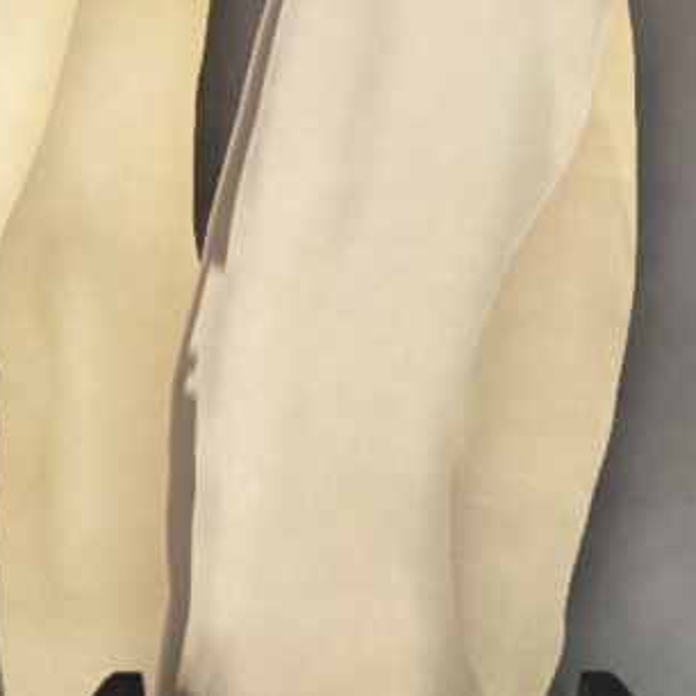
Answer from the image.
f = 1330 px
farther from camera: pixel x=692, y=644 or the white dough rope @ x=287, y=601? pixel x=692, y=644
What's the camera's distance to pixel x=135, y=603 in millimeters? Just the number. 158
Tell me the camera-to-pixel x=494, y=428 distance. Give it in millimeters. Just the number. 155
